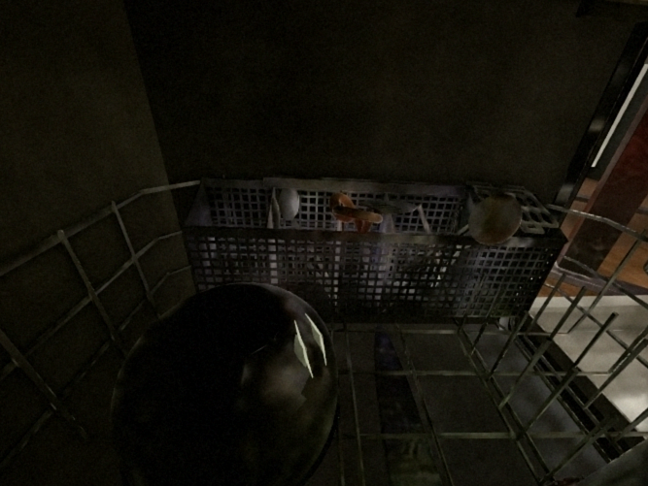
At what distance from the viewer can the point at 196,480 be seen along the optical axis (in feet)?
0.550

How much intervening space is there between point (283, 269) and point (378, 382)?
0.647 ft

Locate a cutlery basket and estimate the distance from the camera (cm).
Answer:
[420, 290], 42.2 cm

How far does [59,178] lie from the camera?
0.721 ft

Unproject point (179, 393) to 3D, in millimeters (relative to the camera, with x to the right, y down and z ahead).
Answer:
(-93, 98, 178)

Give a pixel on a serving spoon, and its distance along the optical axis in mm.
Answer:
[490, 227], 287 mm

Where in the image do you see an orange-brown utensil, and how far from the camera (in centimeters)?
[347,212], 25.0 centimeters

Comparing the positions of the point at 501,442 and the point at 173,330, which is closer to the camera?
the point at 173,330

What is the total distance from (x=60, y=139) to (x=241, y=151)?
0.556 feet

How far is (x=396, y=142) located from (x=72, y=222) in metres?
0.347

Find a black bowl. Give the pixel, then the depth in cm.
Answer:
(256,372), 18.8 cm

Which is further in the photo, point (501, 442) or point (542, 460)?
point (501, 442)

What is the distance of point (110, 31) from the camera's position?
10.35 inches

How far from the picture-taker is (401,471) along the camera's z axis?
26.7 cm

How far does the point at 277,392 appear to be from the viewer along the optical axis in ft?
0.615

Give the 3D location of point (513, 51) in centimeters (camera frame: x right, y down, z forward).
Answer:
(22.1, -22.2, 29.6)

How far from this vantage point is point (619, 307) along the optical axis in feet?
1.514

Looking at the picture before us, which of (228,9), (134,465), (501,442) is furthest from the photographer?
(501,442)

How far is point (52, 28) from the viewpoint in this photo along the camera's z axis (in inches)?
8.26

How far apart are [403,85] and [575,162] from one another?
0.271 metres

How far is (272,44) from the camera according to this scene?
0.294 meters
